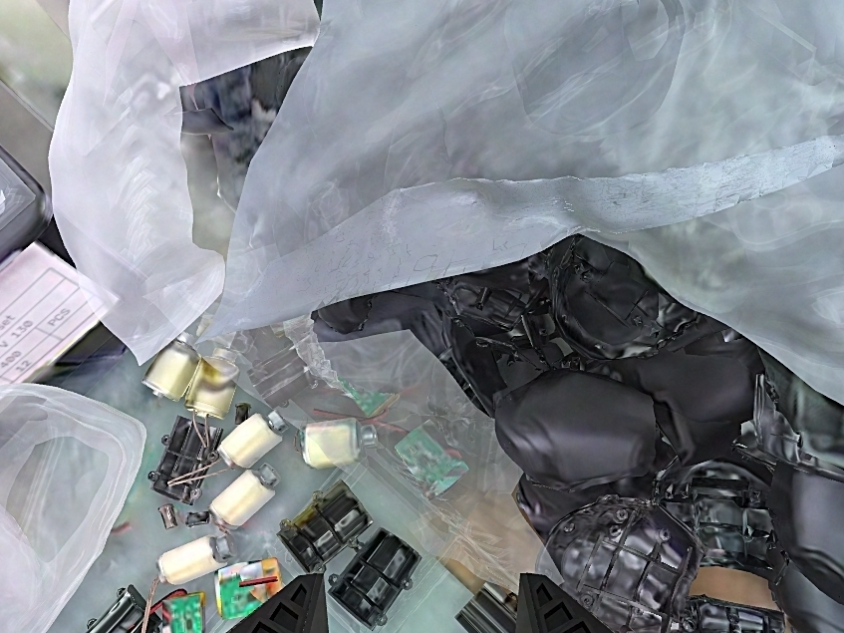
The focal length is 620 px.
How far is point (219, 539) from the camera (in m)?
0.286
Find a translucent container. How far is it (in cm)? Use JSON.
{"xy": [28, 547], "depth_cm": 28.8}
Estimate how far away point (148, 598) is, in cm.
28.6
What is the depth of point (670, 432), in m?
0.233
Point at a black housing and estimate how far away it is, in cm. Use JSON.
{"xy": [589, 434], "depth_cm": 23.2}
